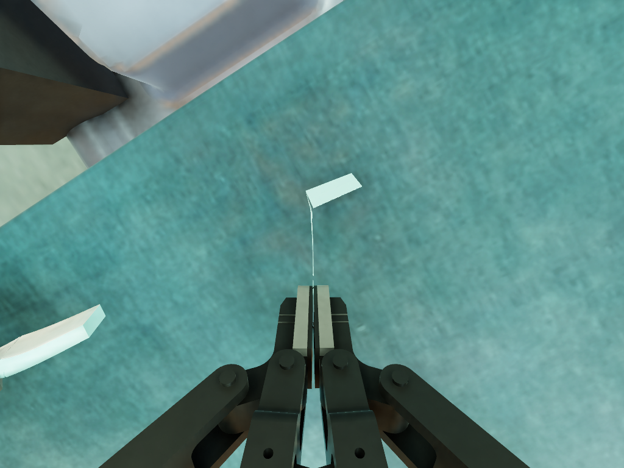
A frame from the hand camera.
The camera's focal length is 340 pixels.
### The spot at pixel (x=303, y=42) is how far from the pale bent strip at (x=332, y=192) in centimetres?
Straight line: 7.4cm.

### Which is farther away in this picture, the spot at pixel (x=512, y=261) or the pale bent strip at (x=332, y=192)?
The more distant is the spot at pixel (x=512, y=261).

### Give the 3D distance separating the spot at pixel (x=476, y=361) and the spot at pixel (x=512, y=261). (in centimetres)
6.3cm or so.

